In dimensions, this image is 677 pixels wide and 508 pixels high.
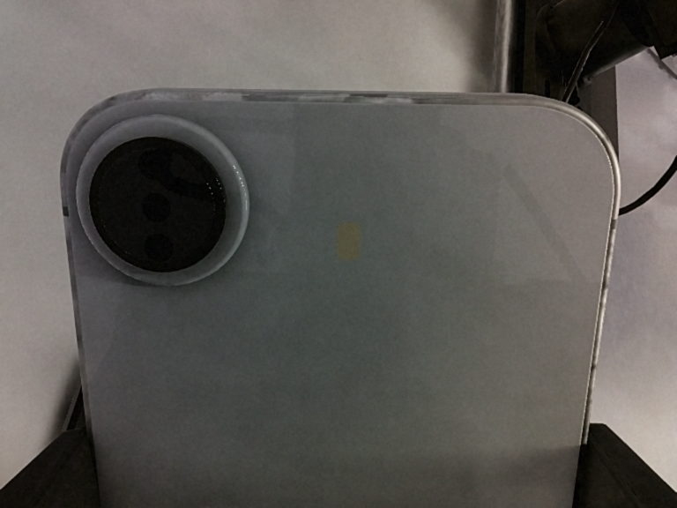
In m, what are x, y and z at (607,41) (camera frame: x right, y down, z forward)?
(0.191, -0.151, 0.465)

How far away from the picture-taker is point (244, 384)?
0.297ft

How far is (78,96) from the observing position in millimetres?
285

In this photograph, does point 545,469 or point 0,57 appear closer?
point 545,469

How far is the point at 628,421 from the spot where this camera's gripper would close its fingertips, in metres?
0.476

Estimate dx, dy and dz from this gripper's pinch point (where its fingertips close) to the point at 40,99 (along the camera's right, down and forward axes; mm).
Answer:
(-124, -96, 174)

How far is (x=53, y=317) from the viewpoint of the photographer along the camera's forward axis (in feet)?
0.840

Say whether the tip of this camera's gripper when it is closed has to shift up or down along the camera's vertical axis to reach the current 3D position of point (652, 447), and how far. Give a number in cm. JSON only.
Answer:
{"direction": "down", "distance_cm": 12.3}

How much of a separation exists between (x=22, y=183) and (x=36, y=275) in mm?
38

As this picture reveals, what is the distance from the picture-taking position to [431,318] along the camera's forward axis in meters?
0.086

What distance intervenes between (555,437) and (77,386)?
0.685 ft

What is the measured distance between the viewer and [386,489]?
94 millimetres

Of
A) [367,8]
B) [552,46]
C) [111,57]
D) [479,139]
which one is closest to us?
[479,139]

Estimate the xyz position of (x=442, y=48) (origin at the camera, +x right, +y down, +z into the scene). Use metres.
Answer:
(0.074, -0.146, 0.466)

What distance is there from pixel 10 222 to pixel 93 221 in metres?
0.199

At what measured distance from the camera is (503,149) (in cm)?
8.0

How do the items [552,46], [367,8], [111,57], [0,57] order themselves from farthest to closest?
1. [552,46]
2. [367,8]
3. [111,57]
4. [0,57]

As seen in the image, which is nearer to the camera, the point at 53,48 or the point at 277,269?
the point at 277,269

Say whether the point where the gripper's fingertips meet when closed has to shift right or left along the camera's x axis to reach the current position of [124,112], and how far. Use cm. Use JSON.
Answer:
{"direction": "left", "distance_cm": 2.5}

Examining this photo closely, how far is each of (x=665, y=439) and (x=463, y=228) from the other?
541 millimetres

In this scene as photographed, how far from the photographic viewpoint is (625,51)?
469 mm

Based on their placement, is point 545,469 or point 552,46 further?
point 552,46

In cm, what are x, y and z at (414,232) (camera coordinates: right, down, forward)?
(1.0, -0.3, 8.3)

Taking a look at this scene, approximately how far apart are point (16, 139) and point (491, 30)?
376mm

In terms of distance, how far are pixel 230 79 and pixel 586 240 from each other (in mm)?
286

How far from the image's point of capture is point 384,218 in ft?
0.272

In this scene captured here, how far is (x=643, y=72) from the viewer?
0.698 metres
